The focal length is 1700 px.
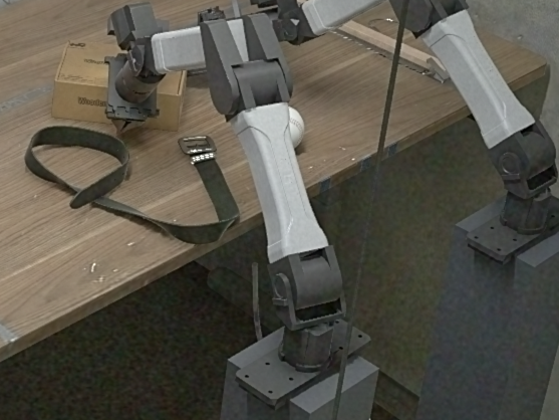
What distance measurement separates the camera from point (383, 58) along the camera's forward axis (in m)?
2.961

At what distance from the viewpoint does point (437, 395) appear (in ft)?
8.830

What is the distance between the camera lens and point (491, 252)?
2.474 metres

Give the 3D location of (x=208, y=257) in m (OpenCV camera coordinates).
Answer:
(-0.161, 0.108, 3.849)

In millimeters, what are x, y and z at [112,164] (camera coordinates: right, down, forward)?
(-253, -69, 2568)

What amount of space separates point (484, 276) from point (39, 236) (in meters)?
0.661

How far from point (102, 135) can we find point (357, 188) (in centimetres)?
98.3

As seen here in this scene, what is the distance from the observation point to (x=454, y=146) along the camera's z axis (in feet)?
10.680

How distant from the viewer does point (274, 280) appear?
84.91 inches

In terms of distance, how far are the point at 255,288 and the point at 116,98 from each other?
0.494 meters

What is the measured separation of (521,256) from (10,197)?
746mm

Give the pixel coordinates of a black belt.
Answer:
[97, 189]

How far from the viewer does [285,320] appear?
2.150 metres

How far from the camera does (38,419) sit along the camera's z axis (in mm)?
3357

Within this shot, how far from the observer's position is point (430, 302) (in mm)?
3442
